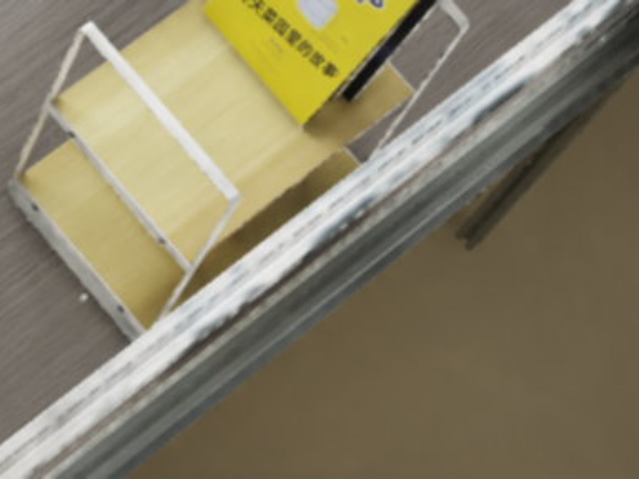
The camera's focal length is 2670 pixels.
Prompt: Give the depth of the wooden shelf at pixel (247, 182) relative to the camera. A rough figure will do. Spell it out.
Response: two hundred forty-four centimetres

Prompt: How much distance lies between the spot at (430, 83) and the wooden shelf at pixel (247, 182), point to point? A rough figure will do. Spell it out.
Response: thirty-nine centimetres

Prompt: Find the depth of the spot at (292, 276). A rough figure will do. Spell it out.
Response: two hundred sixty-five centimetres

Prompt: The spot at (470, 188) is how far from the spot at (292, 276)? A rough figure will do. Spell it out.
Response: twenty-nine centimetres

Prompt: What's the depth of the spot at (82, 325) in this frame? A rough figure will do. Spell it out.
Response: two hundred fifty-eight centimetres

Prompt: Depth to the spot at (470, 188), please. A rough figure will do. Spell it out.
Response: two hundred eighty-six centimetres

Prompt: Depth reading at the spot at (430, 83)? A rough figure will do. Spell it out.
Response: two hundred seventy-seven centimetres

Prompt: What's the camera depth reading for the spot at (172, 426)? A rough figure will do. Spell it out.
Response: two hundred sixty-seven centimetres

